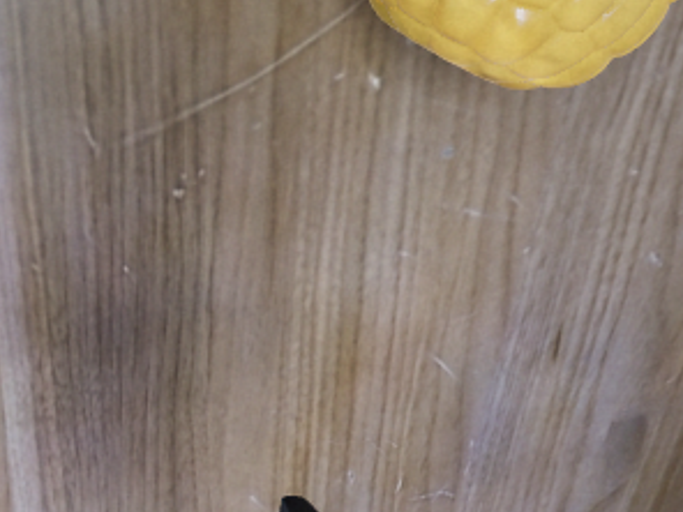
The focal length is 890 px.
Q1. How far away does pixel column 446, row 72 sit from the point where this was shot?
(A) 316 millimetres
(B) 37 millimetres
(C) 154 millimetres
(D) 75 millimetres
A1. (A)

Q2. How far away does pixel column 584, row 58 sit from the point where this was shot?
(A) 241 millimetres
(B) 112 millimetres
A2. (A)

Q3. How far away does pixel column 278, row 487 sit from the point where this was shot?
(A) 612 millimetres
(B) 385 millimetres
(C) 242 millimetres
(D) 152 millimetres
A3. (B)

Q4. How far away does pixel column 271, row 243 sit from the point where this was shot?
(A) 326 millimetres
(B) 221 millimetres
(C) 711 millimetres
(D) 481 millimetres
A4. (A)

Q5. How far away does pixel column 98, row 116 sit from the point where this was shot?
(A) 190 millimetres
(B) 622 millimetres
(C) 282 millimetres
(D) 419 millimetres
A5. (C)

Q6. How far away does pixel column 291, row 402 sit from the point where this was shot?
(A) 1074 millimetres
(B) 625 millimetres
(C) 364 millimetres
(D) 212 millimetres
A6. (C)

